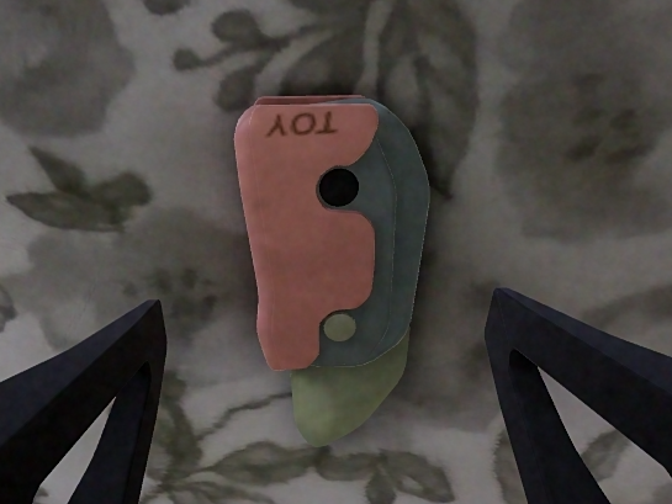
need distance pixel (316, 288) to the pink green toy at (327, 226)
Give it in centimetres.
1.7 cm
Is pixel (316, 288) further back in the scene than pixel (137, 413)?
yes
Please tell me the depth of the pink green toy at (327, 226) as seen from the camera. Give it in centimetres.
13.4 cm
